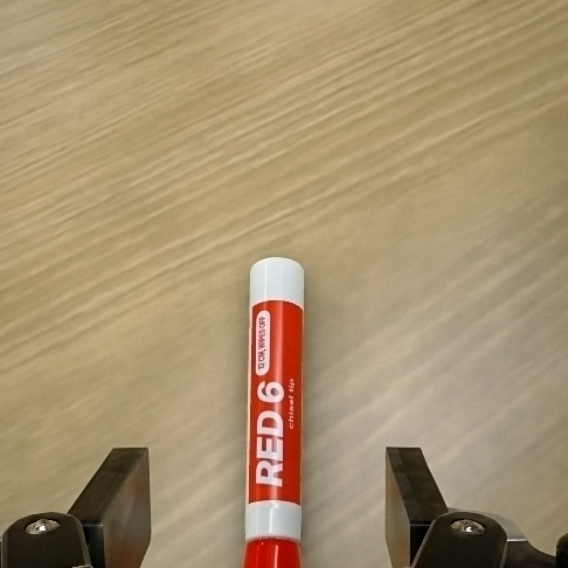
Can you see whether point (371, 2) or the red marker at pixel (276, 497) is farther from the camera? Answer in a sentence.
Out of point (371, 2) and the red marker at pixel (276, 497), the one further from the camera is point (371, 2).

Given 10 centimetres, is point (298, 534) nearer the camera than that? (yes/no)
no

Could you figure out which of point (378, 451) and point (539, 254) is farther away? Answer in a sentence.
Of the pair point (378, 451) and point (539, 254), the one farther out is point (539, 254).

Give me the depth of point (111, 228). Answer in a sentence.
Relative to the camera, point (111, 228) sits at a depth of 28.3 centimetres.

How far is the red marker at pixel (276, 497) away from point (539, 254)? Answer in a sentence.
The 3D distance between the red marker at pixel (276, 497) and point (539, 254) comes to 13.3 centimetres.

